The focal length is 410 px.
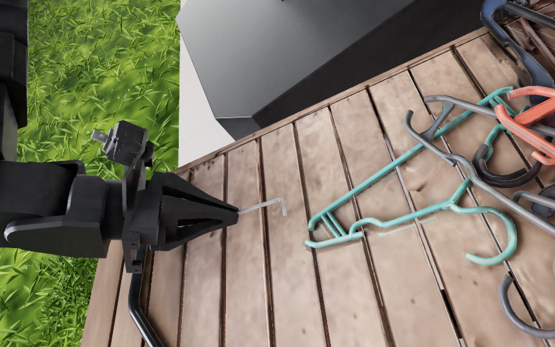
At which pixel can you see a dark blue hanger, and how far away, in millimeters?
[486,13], 438 millimeters

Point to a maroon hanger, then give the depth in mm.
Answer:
(554, 64), 371 mm

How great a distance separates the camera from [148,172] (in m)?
1.41

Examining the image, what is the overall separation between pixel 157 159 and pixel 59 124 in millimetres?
967

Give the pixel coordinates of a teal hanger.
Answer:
[513,238]

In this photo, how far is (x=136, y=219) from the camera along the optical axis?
0.35m

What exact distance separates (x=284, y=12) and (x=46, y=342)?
1.09 m

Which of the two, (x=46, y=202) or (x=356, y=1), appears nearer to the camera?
(x=46, y=202)

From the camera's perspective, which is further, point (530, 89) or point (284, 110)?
point (284, 110)

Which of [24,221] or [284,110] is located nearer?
[24,221]

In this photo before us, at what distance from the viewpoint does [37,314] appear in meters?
1.28

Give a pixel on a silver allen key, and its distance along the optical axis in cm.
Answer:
(274, 201), 40.1 cm

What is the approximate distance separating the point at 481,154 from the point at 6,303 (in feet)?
5.17

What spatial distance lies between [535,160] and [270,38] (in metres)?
0.58

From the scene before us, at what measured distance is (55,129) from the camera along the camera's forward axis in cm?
192.6

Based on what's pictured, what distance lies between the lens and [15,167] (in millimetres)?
368

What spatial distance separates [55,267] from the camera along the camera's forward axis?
4.264ft

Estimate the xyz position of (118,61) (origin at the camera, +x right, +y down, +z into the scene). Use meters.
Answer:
(-0.801, -0.562, 2.083)

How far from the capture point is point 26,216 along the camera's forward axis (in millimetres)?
344

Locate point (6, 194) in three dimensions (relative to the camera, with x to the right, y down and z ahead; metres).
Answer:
(-0.229, 0.017, 0.349)

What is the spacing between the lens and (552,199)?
30.9 cm
